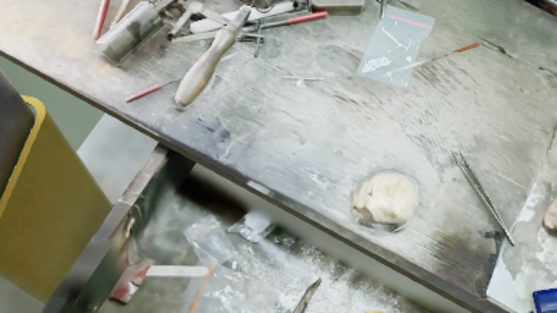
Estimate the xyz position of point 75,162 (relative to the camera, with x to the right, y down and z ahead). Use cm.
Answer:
(-22.0, 0.7, 72.2)

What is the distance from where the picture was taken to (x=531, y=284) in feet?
1.945

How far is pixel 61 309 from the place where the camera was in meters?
0.636

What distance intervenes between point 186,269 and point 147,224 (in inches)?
2.61

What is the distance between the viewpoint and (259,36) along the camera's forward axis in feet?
2.342

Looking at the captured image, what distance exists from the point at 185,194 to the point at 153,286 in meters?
0.114

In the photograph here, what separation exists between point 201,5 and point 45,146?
228 millimetres

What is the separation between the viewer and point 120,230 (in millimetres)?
670

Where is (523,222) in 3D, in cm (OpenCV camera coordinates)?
(24.8, 6.7, 62.1)

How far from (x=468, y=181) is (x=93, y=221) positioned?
1.495ft

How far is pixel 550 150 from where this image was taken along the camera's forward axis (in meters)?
0.656

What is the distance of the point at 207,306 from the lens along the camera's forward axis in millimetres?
702

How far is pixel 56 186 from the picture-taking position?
2.258 feet

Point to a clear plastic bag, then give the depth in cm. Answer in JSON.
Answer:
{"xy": [256, 305], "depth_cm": 70.2}

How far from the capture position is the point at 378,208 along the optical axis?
60.9 centimetres
